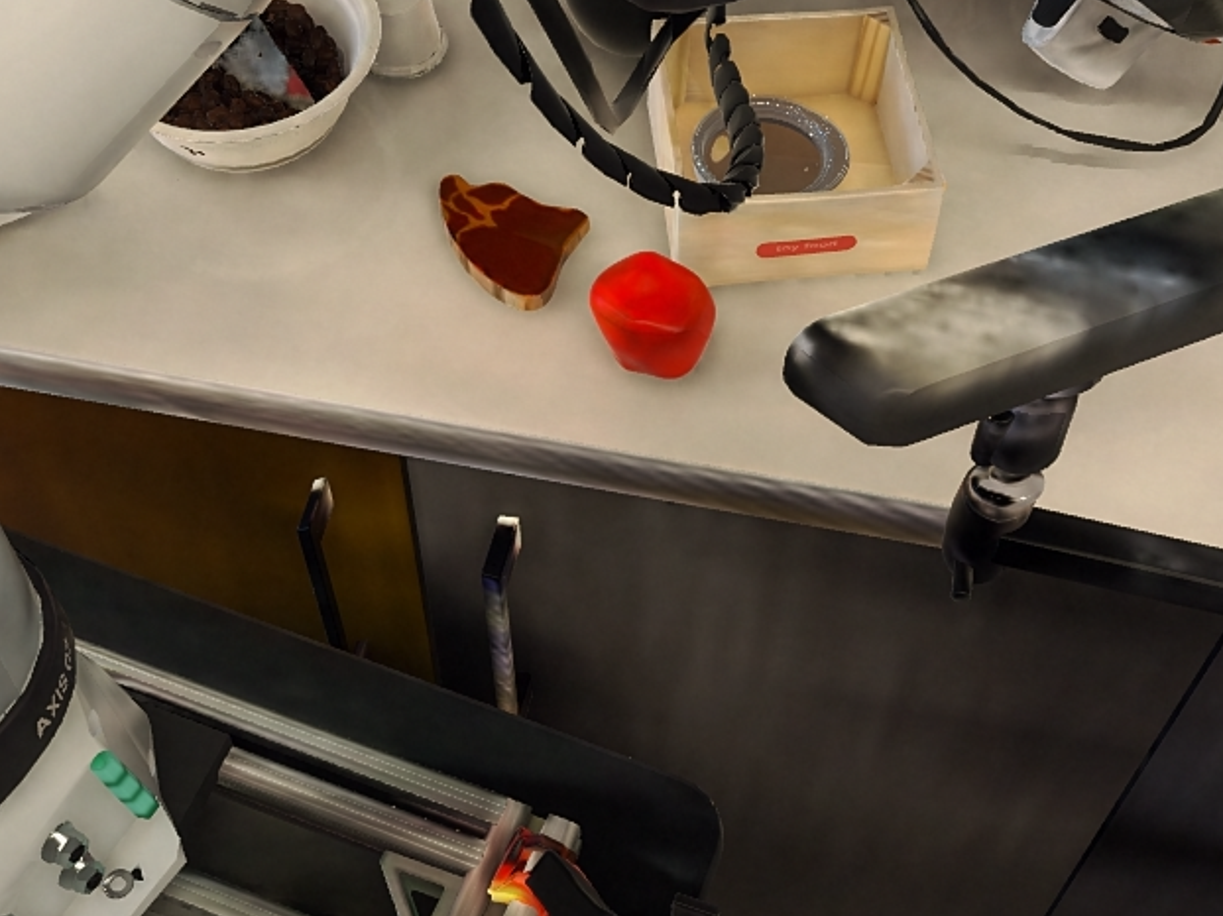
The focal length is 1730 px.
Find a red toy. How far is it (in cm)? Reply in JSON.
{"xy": [634, 309], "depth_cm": 82.9}
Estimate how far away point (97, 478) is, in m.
0.97
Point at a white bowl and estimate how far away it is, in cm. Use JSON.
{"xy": [345, 0], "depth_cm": 95.0}
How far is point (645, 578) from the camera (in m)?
0.95
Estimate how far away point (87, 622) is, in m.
0.87
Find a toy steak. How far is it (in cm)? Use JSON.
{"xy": [514, 246], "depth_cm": 89.4}
